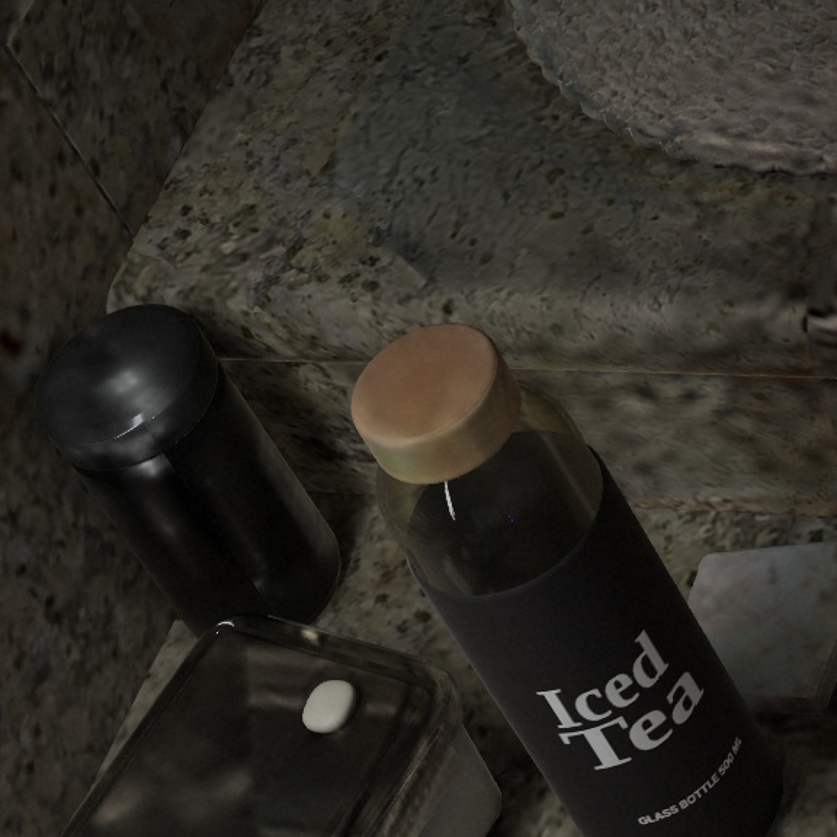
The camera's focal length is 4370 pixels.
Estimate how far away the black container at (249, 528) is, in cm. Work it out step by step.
True size ≈ 6.5 cm
Edges: (117, 528), (265, 430)
Size in the image = √((265 − 117)² + (528 − 430)²) = 178 px
Distance = focal length × true size / size in the image = 4370 × 6.5 / 178 = 159.6 cm
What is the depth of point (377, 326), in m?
1.561
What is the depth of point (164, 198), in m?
1.652
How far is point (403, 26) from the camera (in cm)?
165.7
